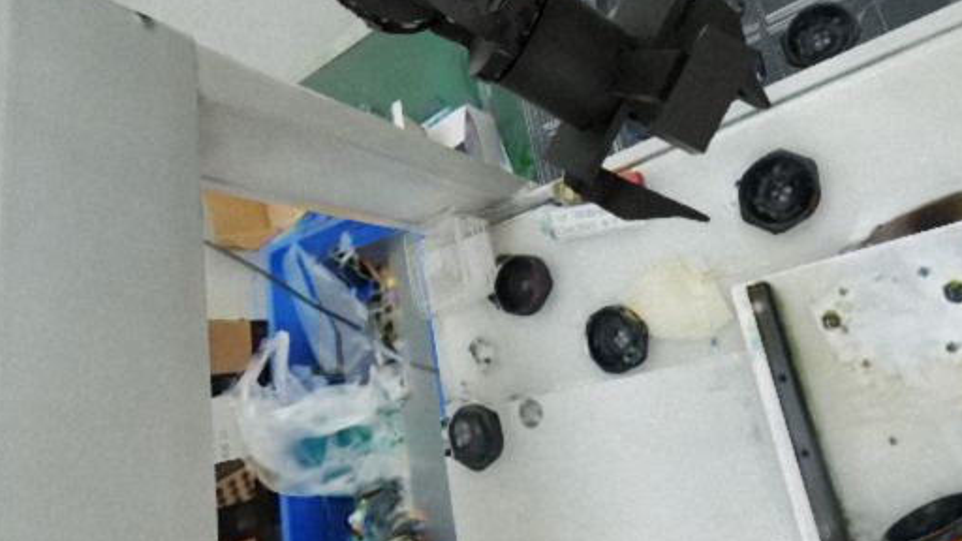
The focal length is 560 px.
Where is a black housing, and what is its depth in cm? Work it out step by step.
Position in the image: (607, 335)
Opposite edges: (591, 313), (642, 364)
Apparent span = √((642 − 591)² + (364 − 313)²) = 72 px
Physical span ≈ 5.2 cm
Depth = focal length × physical span / apparent span = 560 × 5.2 / 72 = 40.4 cm
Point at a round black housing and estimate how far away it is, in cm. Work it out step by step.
Position in the image: (793, 183)
Opposite edges: (764, 231), (796, 154)
Apparent span = √((796 − 764)² + (231 − 154)²) = 83 px
Physical span ≈ 5.2 cm
Depth = focal length × physical span / apparent span = 560 × 5.2 / 83 = 35.1 cm
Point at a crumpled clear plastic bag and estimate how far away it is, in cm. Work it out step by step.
Position in the image: (320, 427)
Opposite edges: (236, 387), (364, 460)
Apparent span = √((364 − 236)² + (460 − 387)²) = 147 px
Physical span ≈ 17.7 cm
Depth = focal length × physical span / apparent span = 560 × 17.7 / 147 = 67.4 cm
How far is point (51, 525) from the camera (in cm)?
17.4
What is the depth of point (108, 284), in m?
0.21
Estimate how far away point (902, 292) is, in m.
0.29
